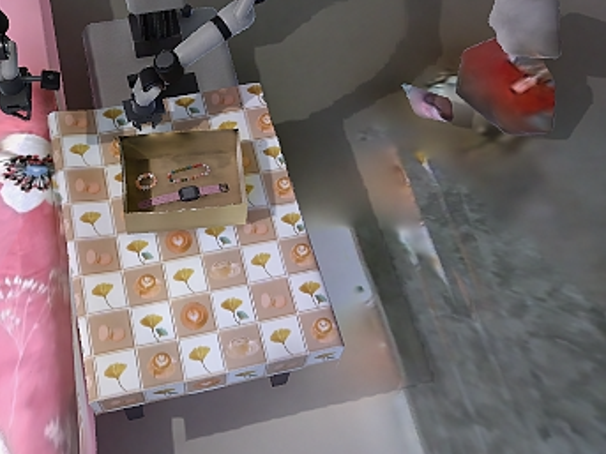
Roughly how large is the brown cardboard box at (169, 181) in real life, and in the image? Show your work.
Real size ~ 32.3 cm
Edge pixels: (122, 185), (243, 175)
Size in pixels = sqrt((243 - 122)**2 + (185 - 175)**2) = 121 px
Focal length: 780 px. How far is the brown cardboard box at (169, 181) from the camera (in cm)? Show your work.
Depth = focal length * real size / size in pixels = 780 * 32.3 / 121 = 208.2 cm
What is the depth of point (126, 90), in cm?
251.3
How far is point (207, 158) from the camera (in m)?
2.120
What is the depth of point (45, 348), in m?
1.810
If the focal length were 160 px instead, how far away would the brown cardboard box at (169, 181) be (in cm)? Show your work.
Depth = focal length * real size / size in pixels = 160 * 32.3 / 121 = 42.7 cm
